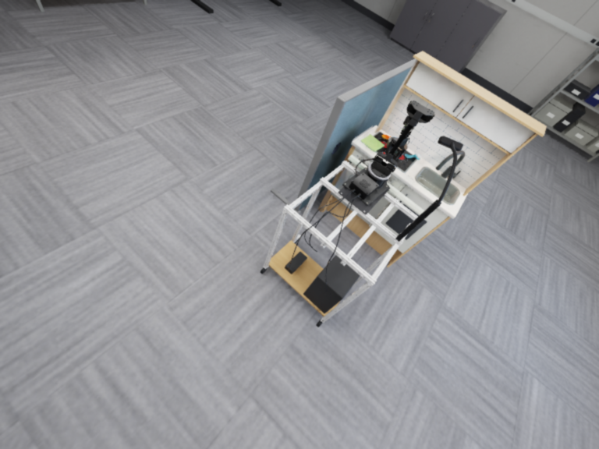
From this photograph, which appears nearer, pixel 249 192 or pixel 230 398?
pixel 230 398

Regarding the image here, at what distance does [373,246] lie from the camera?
1.89 m

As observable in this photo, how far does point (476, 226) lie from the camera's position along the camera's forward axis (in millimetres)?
2344

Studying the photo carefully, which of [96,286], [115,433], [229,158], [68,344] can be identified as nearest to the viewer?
[115,433]

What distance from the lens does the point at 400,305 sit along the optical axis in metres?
1.70

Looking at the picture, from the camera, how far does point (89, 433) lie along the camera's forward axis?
102.8 cm

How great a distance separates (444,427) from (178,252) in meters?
1.71

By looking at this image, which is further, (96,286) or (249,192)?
(249,192)

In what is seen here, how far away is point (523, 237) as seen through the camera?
243.3 cm

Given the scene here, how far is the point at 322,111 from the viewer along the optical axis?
2.72 meters

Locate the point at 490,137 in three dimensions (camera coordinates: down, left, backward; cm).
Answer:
(-40.6, -89.1, -123.2)

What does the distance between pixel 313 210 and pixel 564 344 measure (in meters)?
2.01

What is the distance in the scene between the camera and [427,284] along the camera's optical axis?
6.062 feet

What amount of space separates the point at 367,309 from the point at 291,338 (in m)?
0.52

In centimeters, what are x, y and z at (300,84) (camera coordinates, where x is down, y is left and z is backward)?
(-154.7, -1.3, -291.3)

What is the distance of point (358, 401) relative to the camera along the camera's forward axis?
133.1cm

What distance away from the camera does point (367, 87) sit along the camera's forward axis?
1.34 meters

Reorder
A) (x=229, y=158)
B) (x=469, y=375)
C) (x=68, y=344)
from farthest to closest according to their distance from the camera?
(x=229, y=158), (x=469, y=375), (x=68, y=344)

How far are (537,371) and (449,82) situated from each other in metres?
1.87

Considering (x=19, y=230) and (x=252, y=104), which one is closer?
(x=19, y=230)

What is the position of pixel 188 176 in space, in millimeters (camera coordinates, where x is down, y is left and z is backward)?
(-333, 771, -1829)

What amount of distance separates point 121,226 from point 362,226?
150.2 centimetres

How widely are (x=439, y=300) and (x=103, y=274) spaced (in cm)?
202.9
